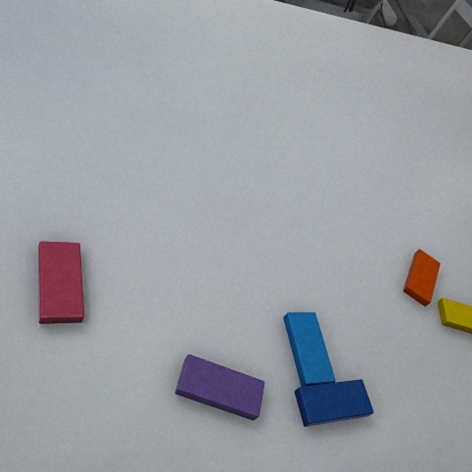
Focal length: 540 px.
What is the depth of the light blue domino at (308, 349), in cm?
31.4
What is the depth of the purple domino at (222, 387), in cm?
27.0
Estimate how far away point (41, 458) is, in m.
0.222
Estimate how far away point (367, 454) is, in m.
0.290
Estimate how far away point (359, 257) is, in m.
0.379
